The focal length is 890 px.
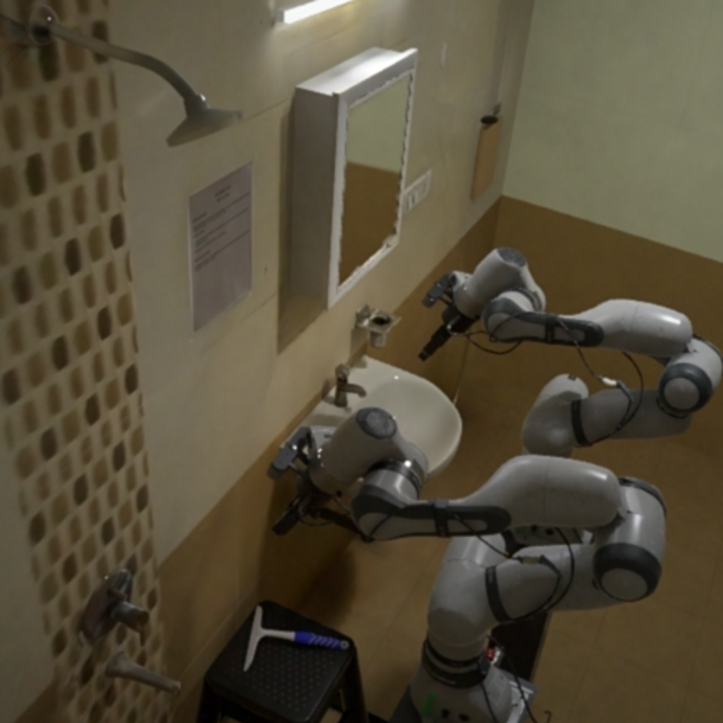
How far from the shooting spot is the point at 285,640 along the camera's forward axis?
229.2 cm

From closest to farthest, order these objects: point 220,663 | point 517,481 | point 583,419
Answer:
point 517,481 < point 583,419 < point 220,663

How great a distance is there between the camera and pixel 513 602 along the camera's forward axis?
1534 millimetres

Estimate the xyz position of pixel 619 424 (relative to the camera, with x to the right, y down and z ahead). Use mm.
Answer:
(549, 135, 1897)

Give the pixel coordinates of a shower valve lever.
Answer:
(139,615)

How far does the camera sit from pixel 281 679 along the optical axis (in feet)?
7.217

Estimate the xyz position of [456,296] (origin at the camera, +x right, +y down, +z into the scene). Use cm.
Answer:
(21.9, -14.9, 204.5)

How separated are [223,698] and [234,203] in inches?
48.87

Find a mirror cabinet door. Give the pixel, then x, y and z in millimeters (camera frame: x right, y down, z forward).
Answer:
[367, 228], at (15, -317, 2122)

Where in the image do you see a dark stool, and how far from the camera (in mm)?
[303, 691], 2177 mm

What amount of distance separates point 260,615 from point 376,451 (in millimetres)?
1034

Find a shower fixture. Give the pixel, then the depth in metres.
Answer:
(205, 118), 1.104 metres

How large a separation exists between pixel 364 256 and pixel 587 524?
3.215ft

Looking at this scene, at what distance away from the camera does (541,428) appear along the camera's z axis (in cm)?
194.5

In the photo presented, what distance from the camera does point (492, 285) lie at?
197.1 centimetres

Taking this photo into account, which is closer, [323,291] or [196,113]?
[196,113]

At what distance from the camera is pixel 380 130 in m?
2.002

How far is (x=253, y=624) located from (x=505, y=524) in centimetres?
112.2

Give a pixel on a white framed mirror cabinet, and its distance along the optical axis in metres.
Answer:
(309, 257), 2.031 metres

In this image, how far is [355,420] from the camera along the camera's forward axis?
1474 mm

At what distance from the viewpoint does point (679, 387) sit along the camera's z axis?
69.38 inches
